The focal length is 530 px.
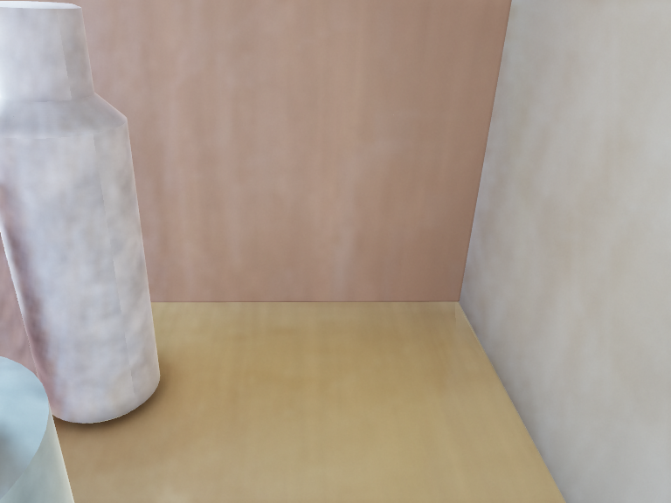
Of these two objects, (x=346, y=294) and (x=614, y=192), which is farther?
(x=346, y=294)

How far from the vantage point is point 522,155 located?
257 mm

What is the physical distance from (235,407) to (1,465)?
152mm

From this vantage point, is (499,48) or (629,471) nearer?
(629,471)

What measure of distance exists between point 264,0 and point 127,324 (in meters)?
0.166

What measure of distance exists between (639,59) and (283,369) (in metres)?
0.206

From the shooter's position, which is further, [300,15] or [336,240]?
[336,240]

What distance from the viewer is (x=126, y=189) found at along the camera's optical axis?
20.8 cm

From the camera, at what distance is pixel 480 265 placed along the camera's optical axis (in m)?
0.312

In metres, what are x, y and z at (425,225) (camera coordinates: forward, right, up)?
(0.319, 0.055, 0.016)

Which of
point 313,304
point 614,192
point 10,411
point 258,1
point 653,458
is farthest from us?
point 313,304

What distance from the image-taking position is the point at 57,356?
218 millimetres

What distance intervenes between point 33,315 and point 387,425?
15.8 centimetres

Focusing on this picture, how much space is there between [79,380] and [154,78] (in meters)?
0.151

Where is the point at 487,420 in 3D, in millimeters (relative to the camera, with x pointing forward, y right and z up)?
(250, 72, -80)

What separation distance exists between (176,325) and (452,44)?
0.217m

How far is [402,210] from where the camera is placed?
0.313m

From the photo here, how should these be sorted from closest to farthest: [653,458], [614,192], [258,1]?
[653,458]
[614,192]
[258,1]

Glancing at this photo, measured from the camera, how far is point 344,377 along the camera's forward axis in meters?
0.273

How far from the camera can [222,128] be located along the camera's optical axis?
28.4 cm

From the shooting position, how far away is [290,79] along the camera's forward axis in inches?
10.84

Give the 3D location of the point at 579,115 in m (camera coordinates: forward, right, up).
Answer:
(0.206, 0.095, 0.053)

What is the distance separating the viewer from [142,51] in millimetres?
264
